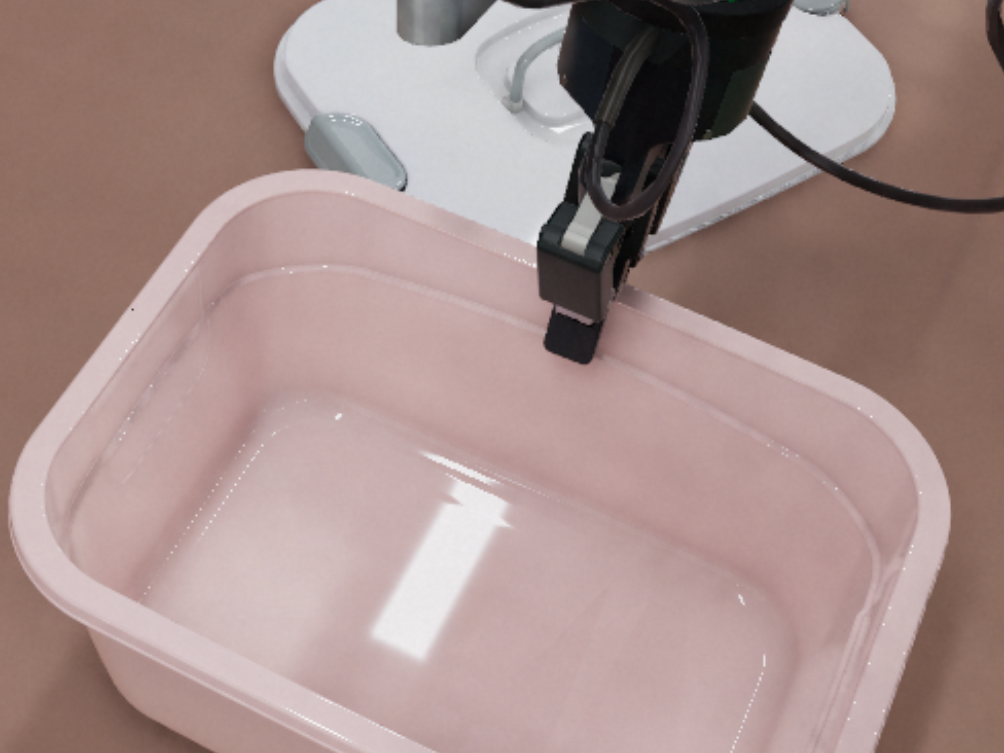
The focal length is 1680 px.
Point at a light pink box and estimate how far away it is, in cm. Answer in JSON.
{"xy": [389, 496], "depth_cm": 80.3}
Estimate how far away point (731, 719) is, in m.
0.748
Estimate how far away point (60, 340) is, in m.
0.851
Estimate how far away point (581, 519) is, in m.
0.800
